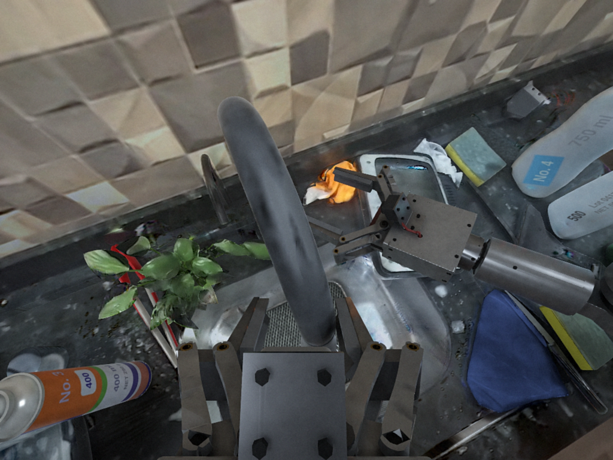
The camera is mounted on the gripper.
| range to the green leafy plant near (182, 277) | 39.9 cm. |
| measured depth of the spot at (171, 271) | 37.5 cm. |
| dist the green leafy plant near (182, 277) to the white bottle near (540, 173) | 67.3 cm. |
